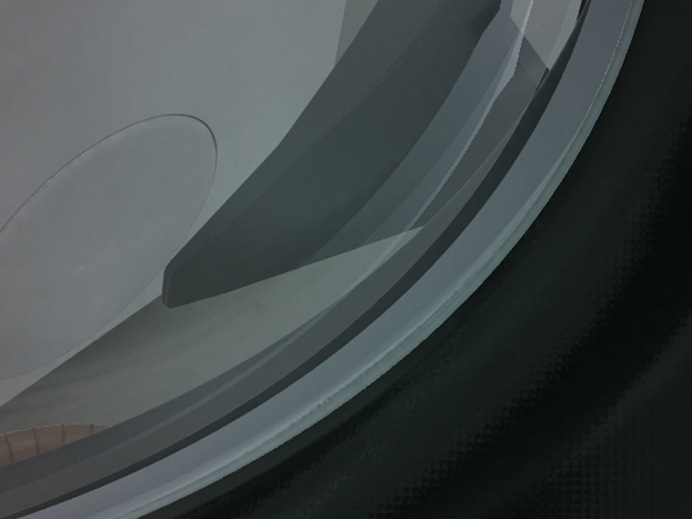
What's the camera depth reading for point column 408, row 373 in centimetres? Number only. 35.9
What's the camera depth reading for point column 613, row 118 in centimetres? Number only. 31.6
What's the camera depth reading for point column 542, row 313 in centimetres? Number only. 34.5
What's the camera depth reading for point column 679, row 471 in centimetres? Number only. 36.3
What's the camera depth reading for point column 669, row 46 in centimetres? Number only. 30.3
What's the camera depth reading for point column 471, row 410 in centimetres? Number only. 36.1
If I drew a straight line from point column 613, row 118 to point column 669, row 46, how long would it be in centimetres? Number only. 1.6
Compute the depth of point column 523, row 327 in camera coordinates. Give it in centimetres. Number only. 34.7
